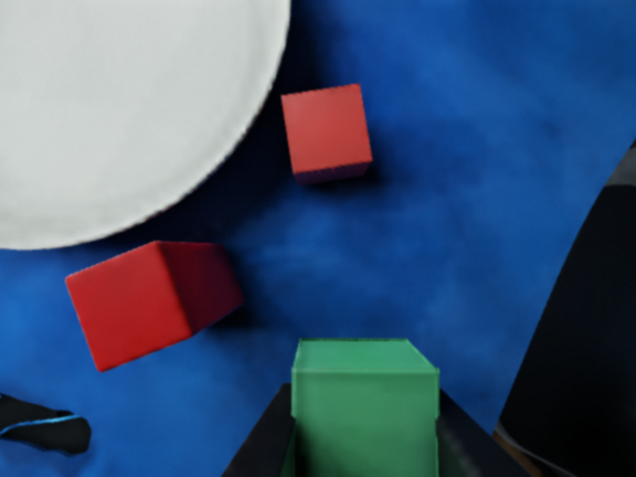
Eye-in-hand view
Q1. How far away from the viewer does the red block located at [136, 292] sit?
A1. about 0.098 m

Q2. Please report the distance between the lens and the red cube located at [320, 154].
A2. about 0.131 m

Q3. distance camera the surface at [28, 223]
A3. about 0.148 m

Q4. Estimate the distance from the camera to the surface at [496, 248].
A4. about 0.155 m

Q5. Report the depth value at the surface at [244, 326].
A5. about 0.155 m

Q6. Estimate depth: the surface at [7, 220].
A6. about 0.148 m

